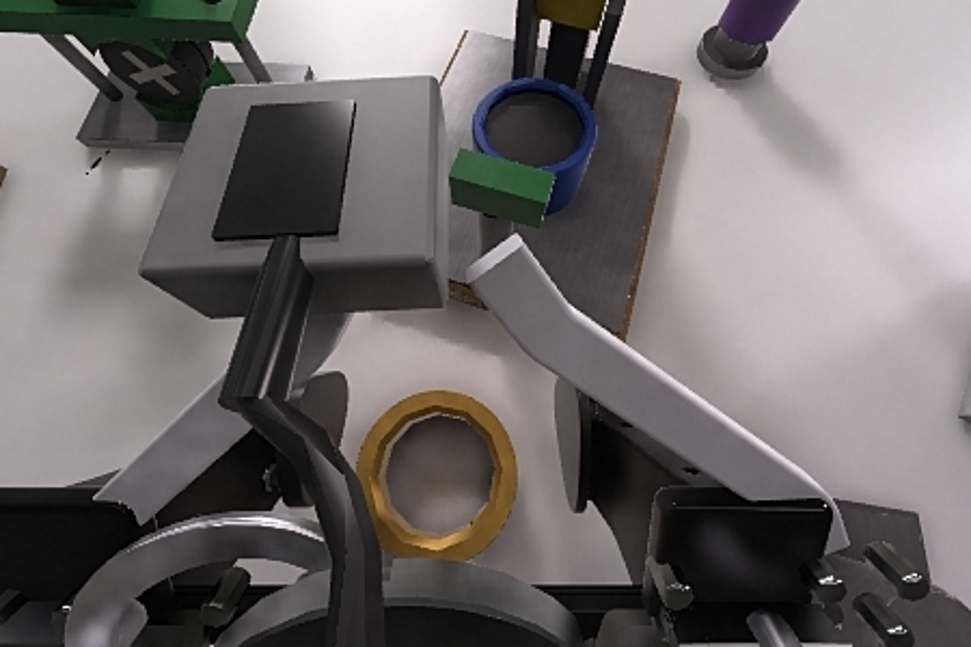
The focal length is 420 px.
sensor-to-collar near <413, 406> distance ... 19.3 cm
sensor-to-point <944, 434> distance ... 21.0 cm
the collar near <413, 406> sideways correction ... 1.8 cm to the left
